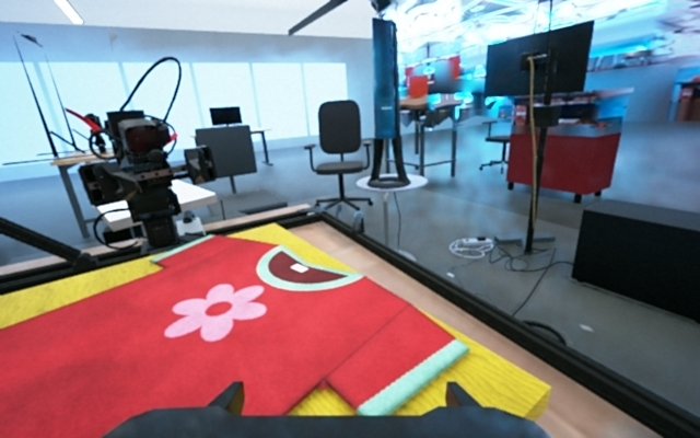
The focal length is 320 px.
Depth of the surface at (590, 317) from the viewer?

about 155.8 centimetres

Depth to the surface at (270, 393), please.

about 23.2 centimetres

Give me the direct distance from the surface at (471, 385) to the surface at (662, 394).

about 145.3 centimetres

Would the surface at (328, 257) be more than 90 centimetres from the camera in this shot? Return a boolean.

false

Which is nearer to us in this shot, the surface at (471, 385) or the surface at (265, 302)?

the surface at (471, 385)

